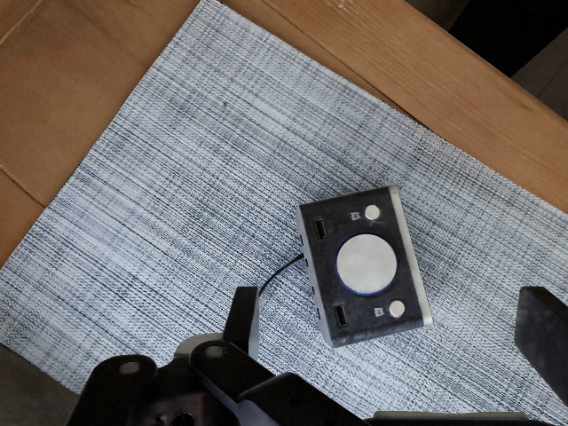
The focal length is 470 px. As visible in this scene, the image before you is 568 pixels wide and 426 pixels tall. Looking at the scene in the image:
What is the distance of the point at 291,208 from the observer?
38.2 centimetres

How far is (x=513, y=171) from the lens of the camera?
389 mm

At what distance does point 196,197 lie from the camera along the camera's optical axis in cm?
38.3

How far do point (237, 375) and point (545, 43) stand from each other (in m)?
0.558

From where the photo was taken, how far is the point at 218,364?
10.4 cm

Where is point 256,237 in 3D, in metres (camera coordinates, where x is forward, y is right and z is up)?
(0.378, -0.022, -0.020)

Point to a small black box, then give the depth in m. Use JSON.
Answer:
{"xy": [364, 263], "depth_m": 0.306}

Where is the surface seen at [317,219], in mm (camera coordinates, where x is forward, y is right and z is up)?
(314, 22, -4)

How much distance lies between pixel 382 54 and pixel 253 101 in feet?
0.390

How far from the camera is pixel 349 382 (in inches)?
14.23

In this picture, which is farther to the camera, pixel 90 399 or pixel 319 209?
pixel 319 209

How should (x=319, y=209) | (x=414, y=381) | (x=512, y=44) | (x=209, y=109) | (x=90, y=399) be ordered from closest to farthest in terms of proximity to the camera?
(x=90, y=399), (x=319, y=209), (x=414, y=381), (x=209, y=109), (x=512, y=44)

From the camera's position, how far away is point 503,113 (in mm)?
397

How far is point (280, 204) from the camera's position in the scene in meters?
0.383

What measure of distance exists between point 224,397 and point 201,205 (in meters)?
0.295

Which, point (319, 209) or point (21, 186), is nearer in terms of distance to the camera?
point (319, 209)

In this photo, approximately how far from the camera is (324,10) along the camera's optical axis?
410 millimetres

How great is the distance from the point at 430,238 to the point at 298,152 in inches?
5.08
